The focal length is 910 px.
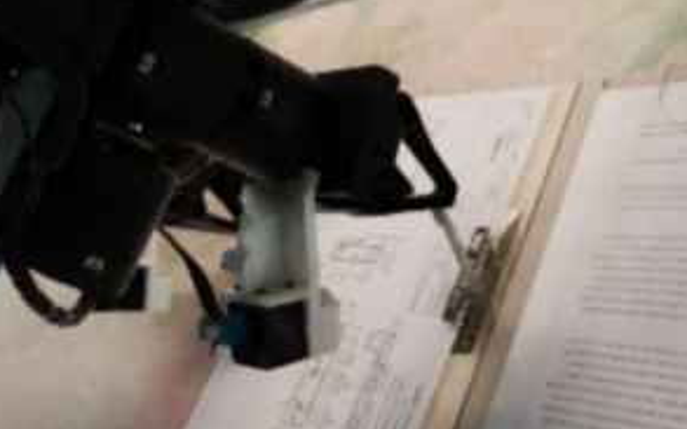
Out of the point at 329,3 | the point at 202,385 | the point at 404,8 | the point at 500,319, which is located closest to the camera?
the point at 500,319

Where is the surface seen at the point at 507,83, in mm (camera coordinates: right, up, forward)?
(118, 94, 644)

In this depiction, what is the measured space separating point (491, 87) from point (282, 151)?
278 millimetres

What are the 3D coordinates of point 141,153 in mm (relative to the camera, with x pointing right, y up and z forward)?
(-85, 26, 388)

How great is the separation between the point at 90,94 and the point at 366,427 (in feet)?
0.89

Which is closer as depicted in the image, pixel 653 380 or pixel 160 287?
pixel 653 380

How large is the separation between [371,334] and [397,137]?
0.607ft

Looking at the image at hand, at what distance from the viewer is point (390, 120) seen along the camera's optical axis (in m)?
0.42

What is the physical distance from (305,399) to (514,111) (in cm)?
23.7

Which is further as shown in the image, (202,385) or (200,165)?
(202,385)

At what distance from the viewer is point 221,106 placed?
392 mm

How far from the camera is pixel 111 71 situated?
1.217ft

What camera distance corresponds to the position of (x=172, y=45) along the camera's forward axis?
0.37 meters

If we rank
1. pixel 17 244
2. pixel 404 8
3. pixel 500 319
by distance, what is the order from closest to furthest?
pixel 17 244 → pixel 500 319 → pixel 404 8

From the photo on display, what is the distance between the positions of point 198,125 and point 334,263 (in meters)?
0.28

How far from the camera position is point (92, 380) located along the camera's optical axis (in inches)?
31.31

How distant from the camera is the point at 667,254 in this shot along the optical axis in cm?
47.0

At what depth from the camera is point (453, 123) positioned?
0.65 meters

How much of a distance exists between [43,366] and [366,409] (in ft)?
1.40

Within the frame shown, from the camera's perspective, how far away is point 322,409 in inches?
22.93

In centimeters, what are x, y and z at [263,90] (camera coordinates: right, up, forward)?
(-3.5, 5.5, 40.2)

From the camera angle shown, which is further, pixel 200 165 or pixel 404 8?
pixel 404 8

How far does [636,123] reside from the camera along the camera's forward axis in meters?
0.53
